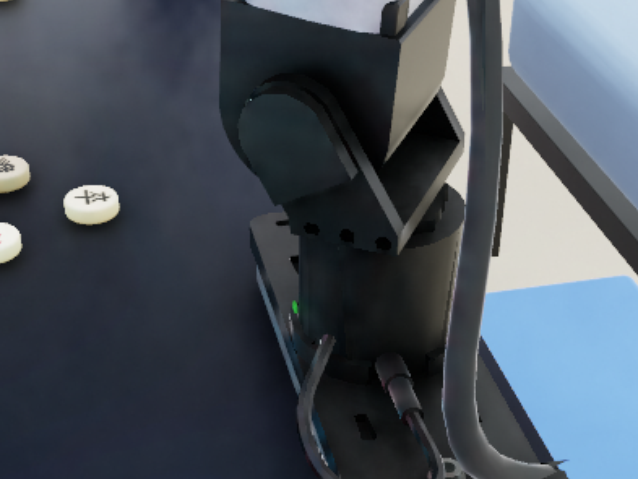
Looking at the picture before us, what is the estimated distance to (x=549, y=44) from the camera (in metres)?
1.613

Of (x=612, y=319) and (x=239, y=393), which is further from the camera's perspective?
(x=612, y=319)

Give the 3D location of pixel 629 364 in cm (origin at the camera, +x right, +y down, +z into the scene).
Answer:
(25.6, 10.3, 98.4)

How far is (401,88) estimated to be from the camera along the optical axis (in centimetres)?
39.6

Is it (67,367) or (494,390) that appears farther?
(67,367)

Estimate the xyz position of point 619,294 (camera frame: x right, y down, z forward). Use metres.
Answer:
(0.269, 0.049, 1.071)

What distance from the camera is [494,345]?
3.300 feet

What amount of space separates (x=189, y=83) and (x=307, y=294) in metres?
0.324

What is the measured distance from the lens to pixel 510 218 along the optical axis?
2068 millimetres

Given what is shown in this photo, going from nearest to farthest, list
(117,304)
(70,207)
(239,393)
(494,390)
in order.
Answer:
(494,390)
(239,393)
(117,304)
(70,207)

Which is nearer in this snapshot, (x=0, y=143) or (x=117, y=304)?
(x=117, y=304)

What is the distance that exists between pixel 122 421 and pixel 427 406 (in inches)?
4.85

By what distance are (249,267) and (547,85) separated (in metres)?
1.136

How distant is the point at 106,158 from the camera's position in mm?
663

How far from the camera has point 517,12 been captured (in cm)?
171.3

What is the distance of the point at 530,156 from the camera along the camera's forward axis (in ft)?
7.420

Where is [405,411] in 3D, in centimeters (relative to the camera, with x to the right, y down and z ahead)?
(3.0, 6.0, 41.7)

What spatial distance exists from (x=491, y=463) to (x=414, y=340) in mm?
88

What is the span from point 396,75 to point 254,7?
0.051 meters

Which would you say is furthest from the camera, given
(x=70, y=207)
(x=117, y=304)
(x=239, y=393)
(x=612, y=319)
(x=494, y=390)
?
(x=612, y=319)

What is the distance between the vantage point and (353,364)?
0.447m

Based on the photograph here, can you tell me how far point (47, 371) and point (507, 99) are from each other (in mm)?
1338

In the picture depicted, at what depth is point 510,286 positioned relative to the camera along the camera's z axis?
1889 mm
